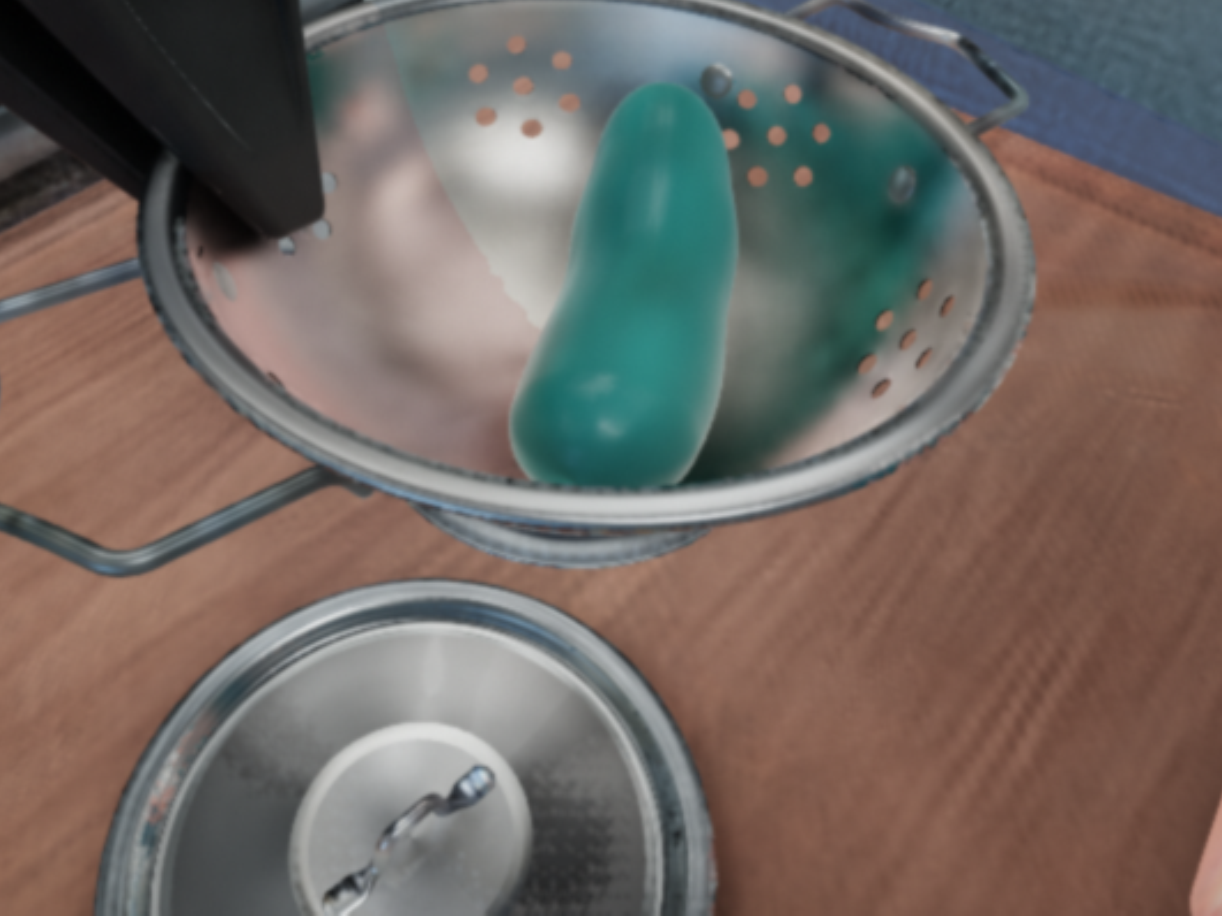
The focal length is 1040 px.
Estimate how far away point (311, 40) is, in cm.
13.9
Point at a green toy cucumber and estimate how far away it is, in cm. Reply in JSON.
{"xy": [654, 408], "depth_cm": 10.3}
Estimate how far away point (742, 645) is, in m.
0.20
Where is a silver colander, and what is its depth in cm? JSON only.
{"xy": [447, 252], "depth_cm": 15.2}
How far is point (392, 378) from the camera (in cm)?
13.4
